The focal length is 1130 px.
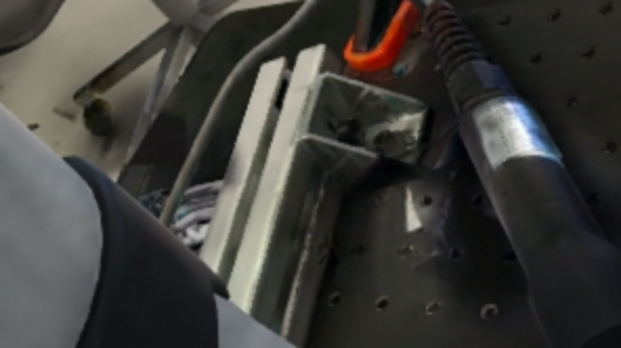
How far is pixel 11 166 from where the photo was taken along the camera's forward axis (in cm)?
21.1

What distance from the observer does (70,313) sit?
0.210 meters

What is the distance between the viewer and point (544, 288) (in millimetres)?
375

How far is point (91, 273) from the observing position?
0.719ft

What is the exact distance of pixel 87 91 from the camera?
2210 millimetres

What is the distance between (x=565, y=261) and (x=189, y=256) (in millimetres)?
163

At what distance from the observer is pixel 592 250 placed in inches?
14.77

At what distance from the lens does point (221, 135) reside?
0.631 metres

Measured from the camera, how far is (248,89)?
64.5 centimetres

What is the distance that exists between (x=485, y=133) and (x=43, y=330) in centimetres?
26.8

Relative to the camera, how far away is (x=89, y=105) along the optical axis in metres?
2.261

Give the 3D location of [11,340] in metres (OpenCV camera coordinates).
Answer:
(-0.053, 0.030, 0.199)

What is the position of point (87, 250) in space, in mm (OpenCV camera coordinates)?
(-44, 15, 221)

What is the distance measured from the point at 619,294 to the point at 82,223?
0.197m

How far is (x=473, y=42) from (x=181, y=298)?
0.296 meters

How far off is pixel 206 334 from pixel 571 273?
0.168 meters

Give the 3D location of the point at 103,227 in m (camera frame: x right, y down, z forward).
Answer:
(-0.042, 0.011, 0.231)
